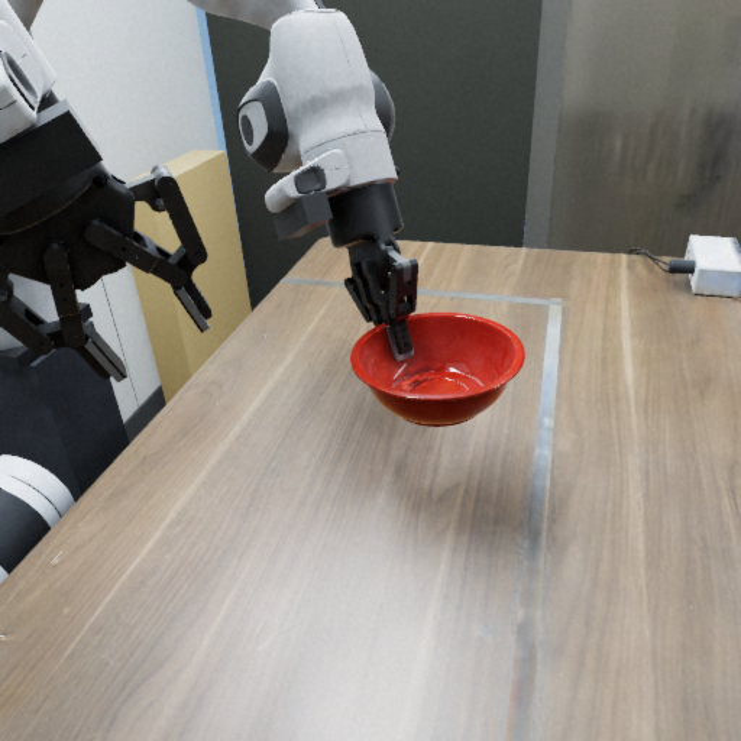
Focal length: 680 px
the bowl @ column 443, row 382 measured width - 15.1 centimetres
the bowl @ column 443, row 382 camera depth - 69.0 centimetres
